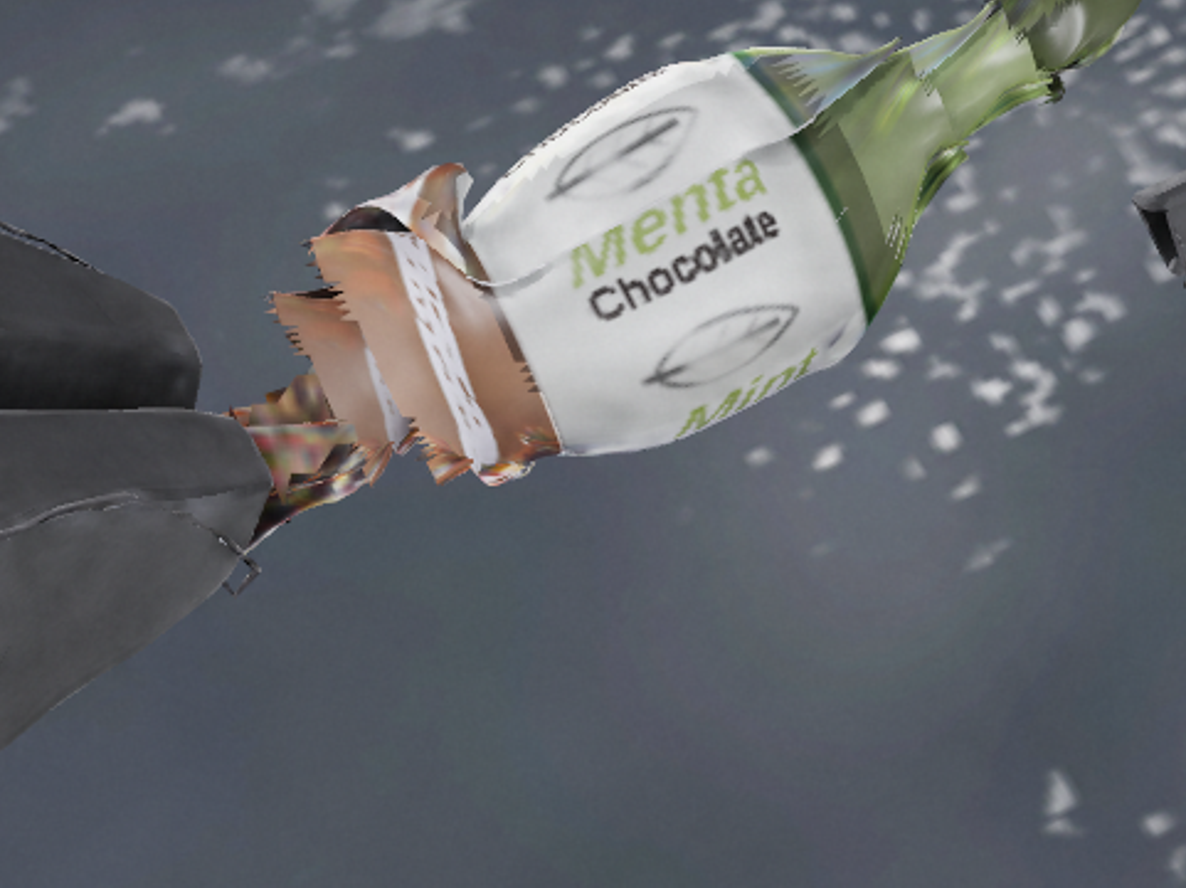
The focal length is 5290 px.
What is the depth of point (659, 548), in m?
0.453
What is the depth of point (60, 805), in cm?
44.2
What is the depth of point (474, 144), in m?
0.480
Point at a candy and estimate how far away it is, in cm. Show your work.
Pixel: (536, 324)
Opposite edges: (626, 84), (762, 399)
Size in the image = sqrt((762 - 626)^2 + (399 - 84)^2) = 343 px
Actual size: about 2.0 cm
Depth = focal length * actual size / size in the image = 5290 * 2.0 / 343 = 30.8 cm
